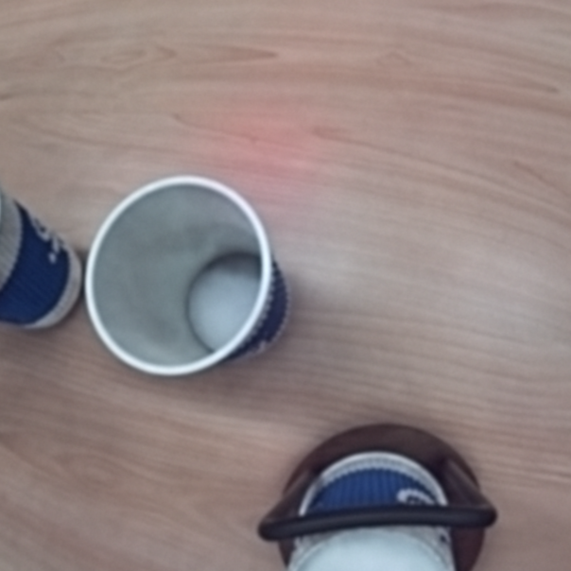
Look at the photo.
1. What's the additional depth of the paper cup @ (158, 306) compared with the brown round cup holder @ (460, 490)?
7.9 cm
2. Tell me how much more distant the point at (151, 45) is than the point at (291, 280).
4.9 cm
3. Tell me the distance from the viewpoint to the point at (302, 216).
26.9 cm
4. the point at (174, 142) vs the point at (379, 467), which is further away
the point at (174, 142)
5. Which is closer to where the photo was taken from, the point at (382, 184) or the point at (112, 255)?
the point at (112, 255)
